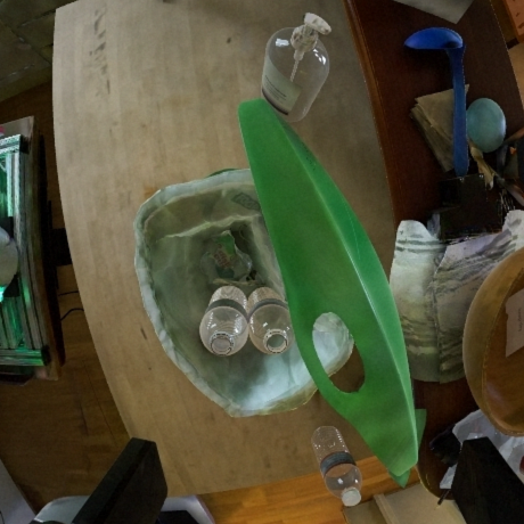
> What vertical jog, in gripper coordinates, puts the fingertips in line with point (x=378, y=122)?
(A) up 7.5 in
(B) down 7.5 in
A
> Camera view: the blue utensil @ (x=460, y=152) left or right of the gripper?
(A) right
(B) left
A
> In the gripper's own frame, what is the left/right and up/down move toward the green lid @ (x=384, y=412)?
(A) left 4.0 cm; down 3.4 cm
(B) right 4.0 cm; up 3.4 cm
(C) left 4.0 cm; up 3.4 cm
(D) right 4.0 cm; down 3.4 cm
D
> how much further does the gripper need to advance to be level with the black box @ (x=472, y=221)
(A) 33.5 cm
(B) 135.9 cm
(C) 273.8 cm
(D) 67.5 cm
A
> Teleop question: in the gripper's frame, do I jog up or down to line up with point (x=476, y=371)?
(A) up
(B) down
B
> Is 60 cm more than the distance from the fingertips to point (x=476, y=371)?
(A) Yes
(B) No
A
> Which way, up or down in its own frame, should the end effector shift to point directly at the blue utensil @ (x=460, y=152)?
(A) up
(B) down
A
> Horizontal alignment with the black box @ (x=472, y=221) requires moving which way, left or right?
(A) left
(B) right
B
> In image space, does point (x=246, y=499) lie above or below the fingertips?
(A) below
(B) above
A
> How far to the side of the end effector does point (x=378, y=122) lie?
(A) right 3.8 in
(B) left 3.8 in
A
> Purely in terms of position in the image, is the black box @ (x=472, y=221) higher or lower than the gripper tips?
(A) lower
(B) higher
B
